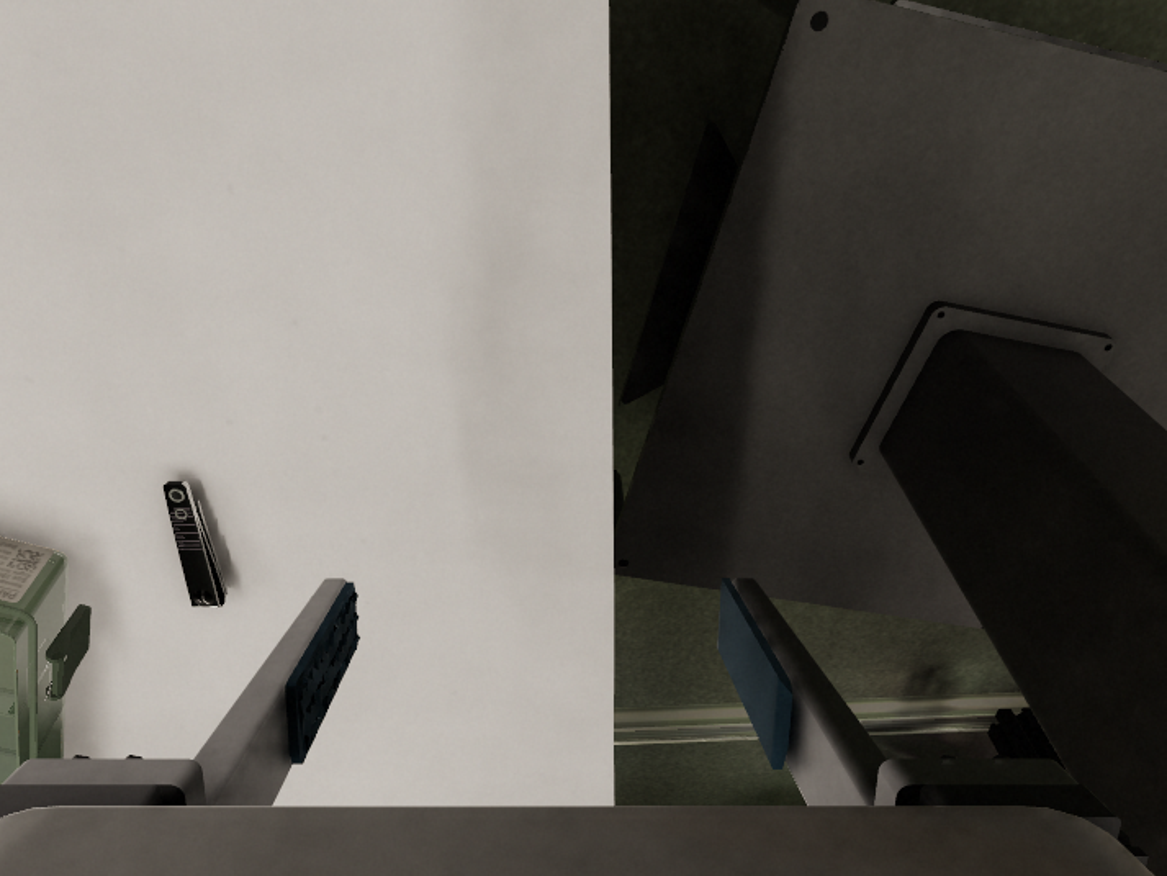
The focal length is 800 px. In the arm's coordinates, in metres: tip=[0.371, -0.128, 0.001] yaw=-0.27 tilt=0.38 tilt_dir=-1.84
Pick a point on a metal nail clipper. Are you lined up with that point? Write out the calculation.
Metal nail clipper: pixel (189, 528)
Going straight down, the gripper lands at: (539, 440)
Gap right in the picture ≈ -0.126 m
Gap up in the picture ≈ -0.033 m
Picture right, in the arm's axes = (cos(yaw), sin(yaw)) = (cos(-0.27), sin(-0.27)) = (0.964, -0.267)
Picture up, in the arm's axes = (-sin(yaw), cos(yaw)) = (0.267, 0.964)
Move = gap right · picture right + gap up · picture up = -0.126 · (0.964, -0.267) + (-0.033) · (0.267, 0.964) = (-0.130, 0.002) m
Target = tip + move = (0.371, -0.128) + (-0.130, 0.002) = (0.241, -0.126) m
Distance to move = √((-0.130)² + 0.002²) = 0.130 m
Lined up (within 0.02 m)? 0.130 ≥ 0.02, so no
